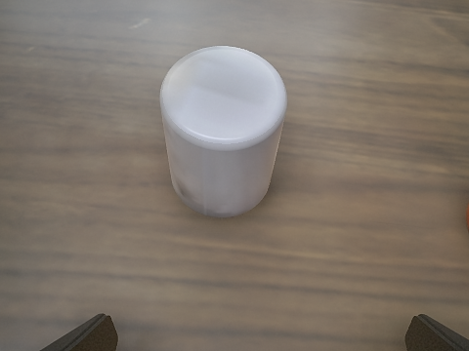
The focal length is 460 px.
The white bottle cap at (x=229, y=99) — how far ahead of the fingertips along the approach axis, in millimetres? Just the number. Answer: 38
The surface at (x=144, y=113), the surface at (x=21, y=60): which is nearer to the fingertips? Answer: surface at (x=144, y=113)
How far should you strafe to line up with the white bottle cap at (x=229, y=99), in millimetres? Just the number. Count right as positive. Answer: -8
